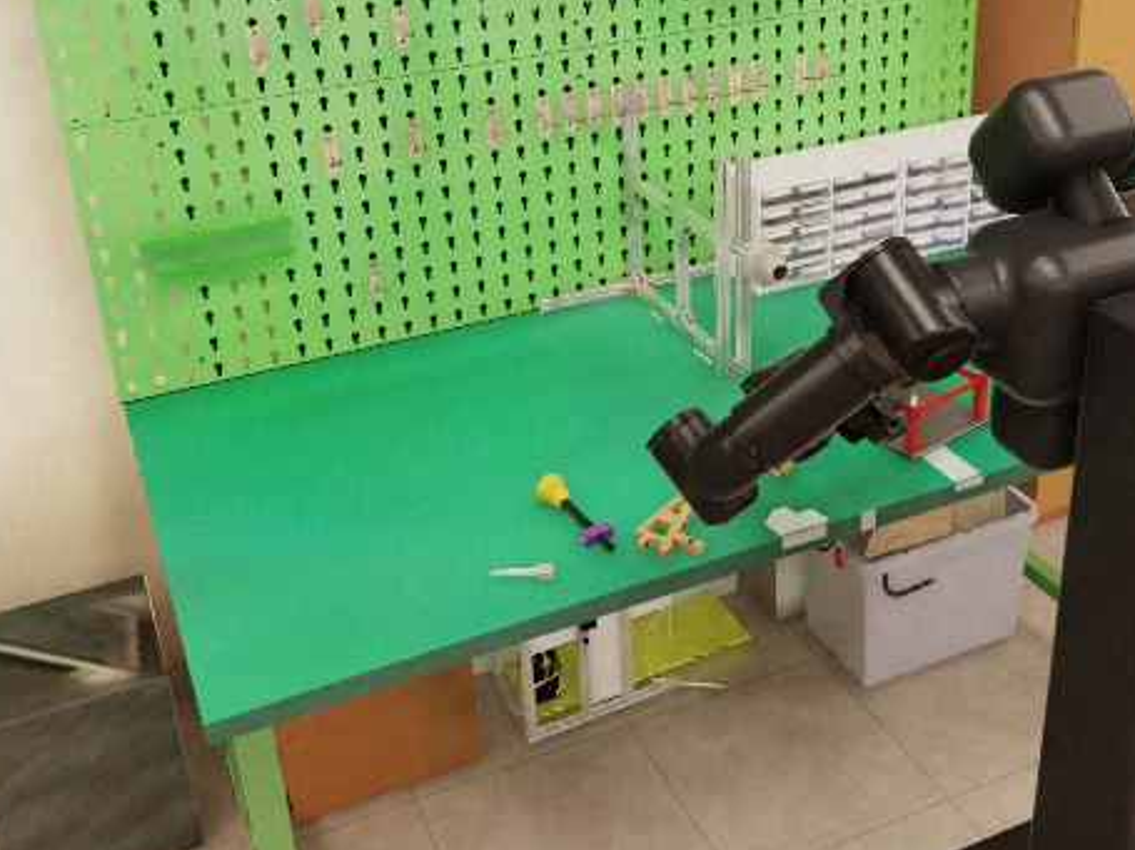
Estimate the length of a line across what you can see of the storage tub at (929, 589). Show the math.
Actual span ~ 47.8 cm
Edges: (811, 628), (1024, 556)
Span in pixels = sqrt((1024 - 811)**2 + (628 - 556)**2) = 225 px
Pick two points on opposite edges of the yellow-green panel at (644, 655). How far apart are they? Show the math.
Actual span ~ 54.2 cm
Edges: (504, 698), (743, 626)
Span in pixels = sqrt((743 - 504)**2 + (698 - 626)**2) = 250 px
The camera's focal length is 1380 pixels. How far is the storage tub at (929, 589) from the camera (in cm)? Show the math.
Depth = focal length * actual span / span in pixels = 1380 * 47.8 / 225 = 293.2 cm
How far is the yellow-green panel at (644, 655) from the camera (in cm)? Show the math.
Depth = focal length * actual span / span in pixels = 1380 * 54.2 / 250 = 299.2 cm
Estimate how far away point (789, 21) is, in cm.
268.9
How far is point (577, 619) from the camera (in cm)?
184.7
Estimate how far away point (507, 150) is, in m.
2.539
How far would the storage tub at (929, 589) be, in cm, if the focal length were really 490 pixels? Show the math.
Depth = focal length * actual span / span in pixels = 490 * 47.8 / 225 = 104.1 cm
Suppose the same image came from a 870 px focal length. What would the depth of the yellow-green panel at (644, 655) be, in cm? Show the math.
Depth = focal length * actual span / span in pixels = 870 * 54.2 / 250 = 188.6 cm
